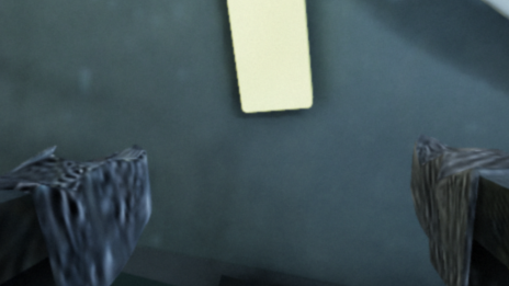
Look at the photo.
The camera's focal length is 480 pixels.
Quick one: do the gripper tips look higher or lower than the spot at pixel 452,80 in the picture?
lower
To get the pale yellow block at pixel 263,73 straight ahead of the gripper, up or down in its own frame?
down
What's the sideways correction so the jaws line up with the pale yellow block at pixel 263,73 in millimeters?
13 millimeters left
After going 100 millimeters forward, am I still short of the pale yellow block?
no
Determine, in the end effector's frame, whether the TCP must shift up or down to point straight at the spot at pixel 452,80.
down
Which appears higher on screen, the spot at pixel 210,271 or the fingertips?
the fingertips
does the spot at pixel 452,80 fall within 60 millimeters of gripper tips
no
